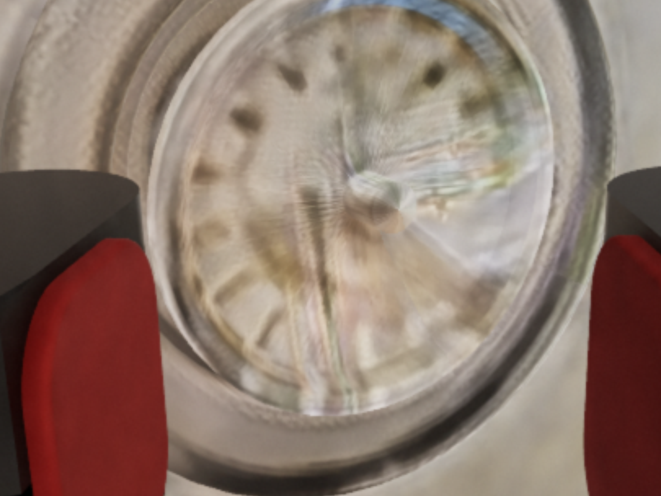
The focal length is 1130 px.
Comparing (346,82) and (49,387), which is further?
(346,82)

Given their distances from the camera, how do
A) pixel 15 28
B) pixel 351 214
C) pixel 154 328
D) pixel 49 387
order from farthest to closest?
pixel 351 214, pixel 15 28, pixel 154 328, pixel 49 387

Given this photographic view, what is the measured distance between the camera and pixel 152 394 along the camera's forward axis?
124mm

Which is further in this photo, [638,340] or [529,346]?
[529,346]

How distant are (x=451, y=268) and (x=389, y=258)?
0.044 ft

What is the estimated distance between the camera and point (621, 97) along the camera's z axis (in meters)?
0.22

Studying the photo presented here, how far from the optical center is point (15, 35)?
0.17 m

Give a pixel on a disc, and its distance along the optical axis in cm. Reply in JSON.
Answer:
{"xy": [281, 144], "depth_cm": 18.0}

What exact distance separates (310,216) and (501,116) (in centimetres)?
4.0

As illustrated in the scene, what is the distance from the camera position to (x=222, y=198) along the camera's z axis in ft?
0.58

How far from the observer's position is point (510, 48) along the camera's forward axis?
0.19m

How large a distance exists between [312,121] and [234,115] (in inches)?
0.54

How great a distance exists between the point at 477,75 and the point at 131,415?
0.330ft

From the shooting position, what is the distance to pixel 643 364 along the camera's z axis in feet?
0.34

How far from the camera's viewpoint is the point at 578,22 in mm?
210

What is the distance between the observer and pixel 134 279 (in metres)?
0.12

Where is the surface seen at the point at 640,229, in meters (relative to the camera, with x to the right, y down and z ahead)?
(0.031, -0.002, 0.112)

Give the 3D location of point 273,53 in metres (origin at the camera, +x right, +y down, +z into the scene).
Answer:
(-0.009, -0.030, 0.175)
